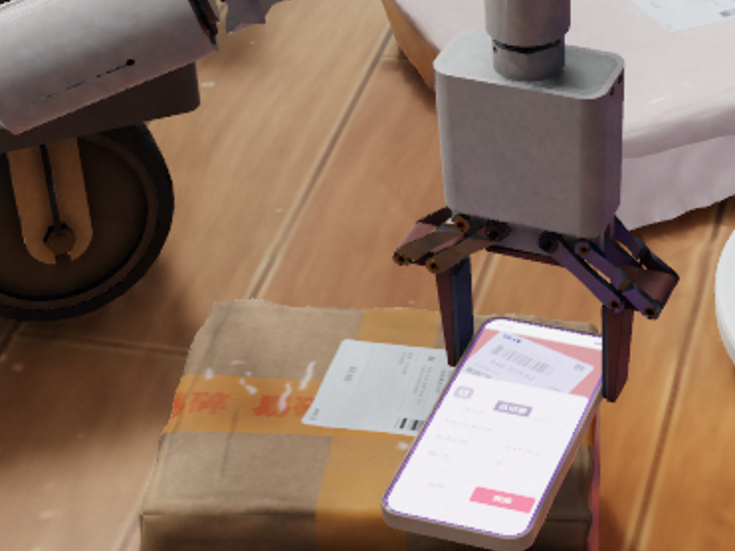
Q1. The point at [702, 213] or the point at [611, 157]: which one is nearer the camera?
A: the point at [702, 213] B: the point at [611, 157]
A1. B

Q2. What's the straight distance from the point at [611, 157] over to the smartphone at [525, 367]?
A: 0.08 m B: 0.15 m C: 0.28 m D: 0.04 m
A2. B

Q3. Along the viewing direction, how far away is the smartphone at [525, 367]?
A: 0.61 m B: 0.33 m C: 0.17 m D: 1.14 m
A3. D

Q4. Give me the depth of the point at [100, 264].
A: 3.06 m B: 1.50 m
A4. B

Q5. If I'm looking through this camera, how far away is the point at [133, 278]?
A: 0.73 m B: 0.36 m C: 0.17 m D: 1.51 m
A5. D

Q6. How far does the camera sit from the point at [413, 484]?
A: 1.08 m B: 0.65 m
A6. A

Q7. farther from camera: the point at [569, 222] than the point at [315, 133]?
A: Yes B: No
A7. B

